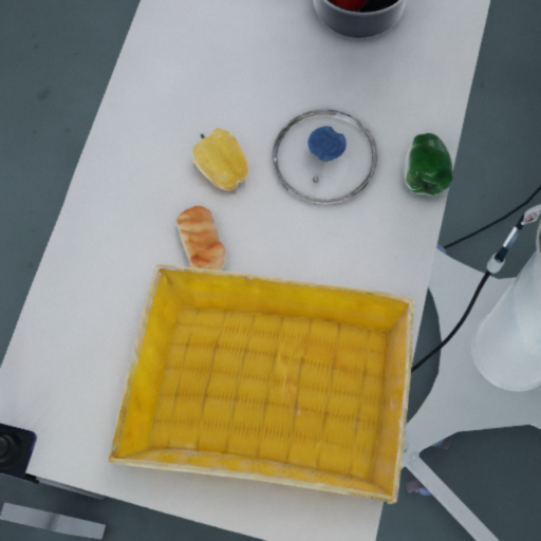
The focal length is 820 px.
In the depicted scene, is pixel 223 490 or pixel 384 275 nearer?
pixel 223 490

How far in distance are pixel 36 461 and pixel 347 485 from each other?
17.70 inches

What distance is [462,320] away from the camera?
5.655 ft

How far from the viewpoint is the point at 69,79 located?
229.0 centimetres

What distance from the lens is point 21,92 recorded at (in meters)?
2.280

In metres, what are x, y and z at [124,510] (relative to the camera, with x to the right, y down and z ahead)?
(-0.336, 0.552, 1.889)

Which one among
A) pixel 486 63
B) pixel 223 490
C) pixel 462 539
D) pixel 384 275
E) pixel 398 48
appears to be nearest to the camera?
pixel 223 490

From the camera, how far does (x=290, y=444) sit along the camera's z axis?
1178 mm

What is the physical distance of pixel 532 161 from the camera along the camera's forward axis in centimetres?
216.3

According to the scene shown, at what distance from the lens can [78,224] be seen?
1318mm

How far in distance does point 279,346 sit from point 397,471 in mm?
257

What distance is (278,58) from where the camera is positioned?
1.413 m

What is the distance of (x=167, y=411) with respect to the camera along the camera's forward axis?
1.199 meters

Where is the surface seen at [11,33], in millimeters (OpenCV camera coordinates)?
(-741, -678, 2348)

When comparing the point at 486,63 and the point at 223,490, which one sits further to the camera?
the point at 486,63

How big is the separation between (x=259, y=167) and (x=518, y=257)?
98.2 cm

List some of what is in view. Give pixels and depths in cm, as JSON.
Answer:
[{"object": "yellow bell pepper", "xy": [211, 152], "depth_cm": 128.7}, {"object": "clear glass pot lid", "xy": [340, 164], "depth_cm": 131.6}, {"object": "green bell pepper", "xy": [431, 152], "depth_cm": 126.6}, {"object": "orange brown bread roll", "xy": [201, 237], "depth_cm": 126.5}, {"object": "yellow basket", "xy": [238, 373], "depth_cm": 121.5}]

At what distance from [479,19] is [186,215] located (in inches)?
24.54
